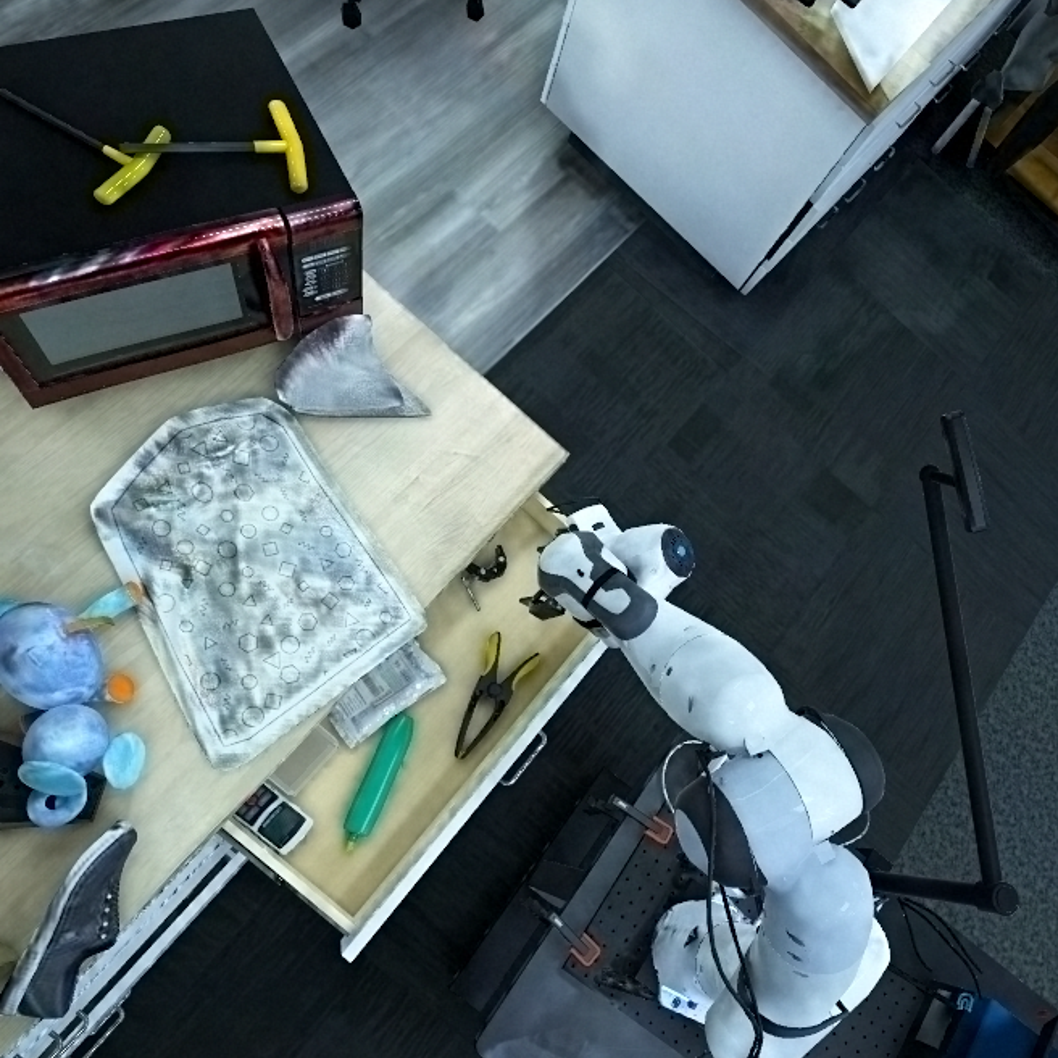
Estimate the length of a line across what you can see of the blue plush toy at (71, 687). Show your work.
Physical size ~ 25.4 cm
Opposite edges: (70, 611), (74, 817)
Size in pixels = sqrt((74 - 70)**2 + (817 - 611)**2) = 206 px
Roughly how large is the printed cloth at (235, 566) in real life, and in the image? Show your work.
Physical size ~ 45.0 cm
Opposite edges: (149, 438), (328, 702)
Size in pixels = sqrt((328 - 149)**2 + (702 - 438)**2) = 319 px
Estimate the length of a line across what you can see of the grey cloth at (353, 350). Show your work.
Physical size ~ 15.6 cm
Opposite edges: (353, 314), (353, 417)
Size in pixels = 417 - 314 = 103 px
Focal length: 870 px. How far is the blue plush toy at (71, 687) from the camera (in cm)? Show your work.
Distance from the camera = focal length * physical size / size in pixels = 870 * 25.4 / 206 = 107.3 cm
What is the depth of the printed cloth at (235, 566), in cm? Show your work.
Distance from the camera = focal length * physical size / size in pixels = 870 * 45.0 / 319 = 122.7 cm
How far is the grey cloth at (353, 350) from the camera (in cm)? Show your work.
Distance from the camera = focal length * physical size / size in pixels = 870 * 15.6 / 103 = 131.8 cm
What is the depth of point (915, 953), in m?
1.501
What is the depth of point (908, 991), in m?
1.469
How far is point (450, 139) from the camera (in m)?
2.542
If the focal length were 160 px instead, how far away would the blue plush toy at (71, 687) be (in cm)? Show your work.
Distance from the camera = focal length * physical size / size in pixels = 160 * 25.4 / 206 = 19.7 cm
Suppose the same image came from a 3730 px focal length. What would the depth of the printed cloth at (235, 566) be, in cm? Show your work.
Distance from the camera = focal length * physical size / size in pixels = 3730 * 45.0 / 319 = 526.2 cm
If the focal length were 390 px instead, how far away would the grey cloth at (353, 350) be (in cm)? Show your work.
Distance from the camera = focal length * physical size / size in pixels = 390 * 15.6 / 103 = 59.1 cm
